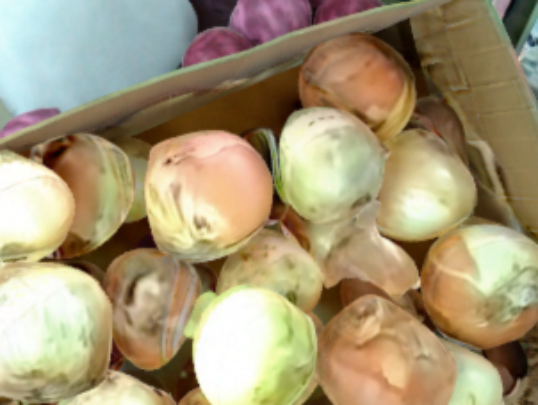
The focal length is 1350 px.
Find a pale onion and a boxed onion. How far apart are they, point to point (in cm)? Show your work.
Pale onion: at (246, 368), depth ≈ 90.9 cm
Boxed onion: at (321, 161), depth ≈ 98.6 cm
Gap across the image ≈ 15.2 cm
Depth gap = 98.6 - 90.9 = 7.7 cm
Distance = √(gap across the image² + depth gap²) = √(15.2² + 7.7²) = 17.0 cm
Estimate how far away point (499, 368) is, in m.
1.09
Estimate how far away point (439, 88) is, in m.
1.17
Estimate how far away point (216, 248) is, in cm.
97.2
